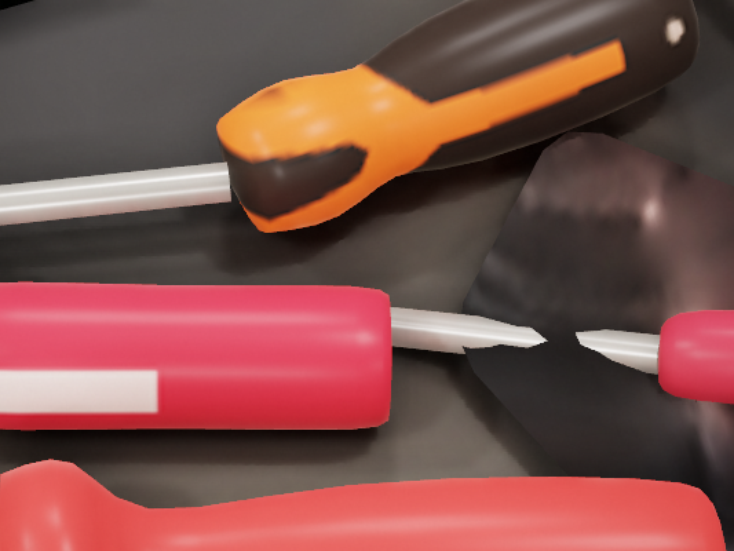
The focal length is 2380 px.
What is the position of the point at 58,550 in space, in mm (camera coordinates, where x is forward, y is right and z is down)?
(351, -46, 41)

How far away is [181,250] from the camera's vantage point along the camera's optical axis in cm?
41.7

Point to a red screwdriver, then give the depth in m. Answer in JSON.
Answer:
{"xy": [725, 373], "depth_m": 0.386}

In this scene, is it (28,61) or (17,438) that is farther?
(28,61)

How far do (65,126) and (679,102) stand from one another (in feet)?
0.368

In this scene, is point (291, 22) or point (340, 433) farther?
point (291, 22)

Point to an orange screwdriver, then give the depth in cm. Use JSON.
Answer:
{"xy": [459, 97], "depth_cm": 40.5}

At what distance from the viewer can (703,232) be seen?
0.413 m

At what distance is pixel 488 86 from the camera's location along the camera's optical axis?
0.406 m

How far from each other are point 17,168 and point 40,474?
8.0 centimetres

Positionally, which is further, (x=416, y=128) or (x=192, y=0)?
(x=192, y=0)

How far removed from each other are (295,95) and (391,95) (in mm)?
17

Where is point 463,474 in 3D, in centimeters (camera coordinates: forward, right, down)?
(39.9, 1.6, 3.3)

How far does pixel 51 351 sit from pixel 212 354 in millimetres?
26

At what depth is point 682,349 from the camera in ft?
1.273

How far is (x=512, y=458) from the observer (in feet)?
1.317

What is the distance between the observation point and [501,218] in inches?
16.66

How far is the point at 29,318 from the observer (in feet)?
1.255

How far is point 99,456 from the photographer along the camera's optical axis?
1.306 feet
